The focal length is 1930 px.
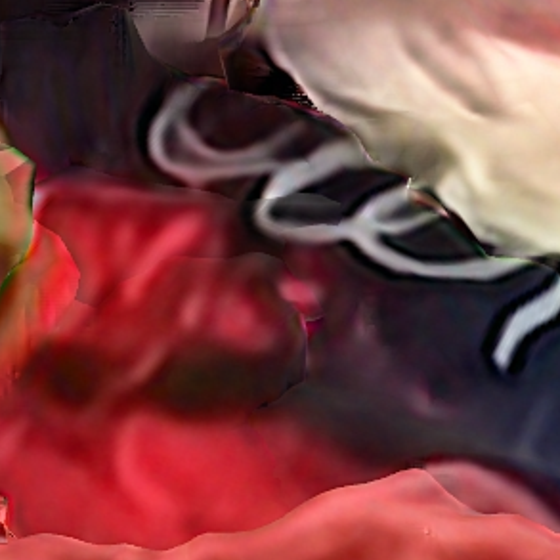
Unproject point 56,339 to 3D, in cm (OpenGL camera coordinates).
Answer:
(-3.0, -0.8, -25.6)

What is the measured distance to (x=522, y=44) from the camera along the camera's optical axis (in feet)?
0.90

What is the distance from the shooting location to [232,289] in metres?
0.25

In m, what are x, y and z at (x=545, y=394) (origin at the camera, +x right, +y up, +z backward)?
(0.031, -0.014, -0.230)

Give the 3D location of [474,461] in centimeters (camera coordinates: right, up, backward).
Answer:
(2.1, -2.0, -20.9)

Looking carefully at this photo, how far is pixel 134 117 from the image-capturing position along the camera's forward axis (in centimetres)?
27.9

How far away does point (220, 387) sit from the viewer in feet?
0.77

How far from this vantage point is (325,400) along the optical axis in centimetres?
23.1

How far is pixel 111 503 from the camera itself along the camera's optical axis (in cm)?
23.2

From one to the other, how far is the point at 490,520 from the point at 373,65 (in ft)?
0.31

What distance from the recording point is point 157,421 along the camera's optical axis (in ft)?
0.78

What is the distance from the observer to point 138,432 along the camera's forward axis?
239mm

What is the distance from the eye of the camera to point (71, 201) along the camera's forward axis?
26.6cm
